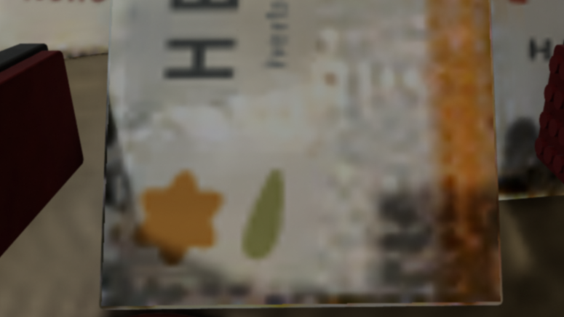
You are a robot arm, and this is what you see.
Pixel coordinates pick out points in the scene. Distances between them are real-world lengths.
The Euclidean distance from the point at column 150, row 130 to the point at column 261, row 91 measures 0.9 inches.
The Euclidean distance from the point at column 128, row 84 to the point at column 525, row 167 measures 4.3 inches.
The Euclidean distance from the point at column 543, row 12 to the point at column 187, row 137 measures 4.5 inches.
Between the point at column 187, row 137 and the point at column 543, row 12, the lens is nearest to the point at column 187, row 137.
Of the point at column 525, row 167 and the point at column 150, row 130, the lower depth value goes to the point at column 150, row 130.
